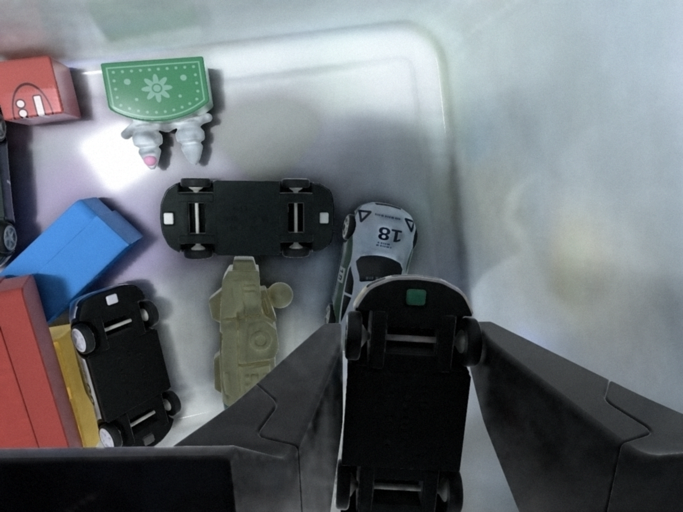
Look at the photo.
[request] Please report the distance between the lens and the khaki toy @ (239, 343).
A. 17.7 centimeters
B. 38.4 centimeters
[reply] A. 17.7 centimeters
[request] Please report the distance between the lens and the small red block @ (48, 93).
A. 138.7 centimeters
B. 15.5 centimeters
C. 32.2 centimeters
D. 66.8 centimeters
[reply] B. 15.5 centimeters
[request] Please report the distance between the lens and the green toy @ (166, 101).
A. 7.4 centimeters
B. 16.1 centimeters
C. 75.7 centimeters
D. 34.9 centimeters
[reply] B. 16.1 centimeters
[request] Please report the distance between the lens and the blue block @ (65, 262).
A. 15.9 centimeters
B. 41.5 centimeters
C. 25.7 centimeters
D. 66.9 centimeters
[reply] A. 15.9 centimeters
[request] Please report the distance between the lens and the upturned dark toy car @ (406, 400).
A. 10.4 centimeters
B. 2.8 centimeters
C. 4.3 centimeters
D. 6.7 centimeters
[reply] A. 10.4 centimeters
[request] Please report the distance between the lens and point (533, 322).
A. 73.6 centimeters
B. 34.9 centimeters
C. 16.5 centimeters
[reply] C. 16.5 centimeters
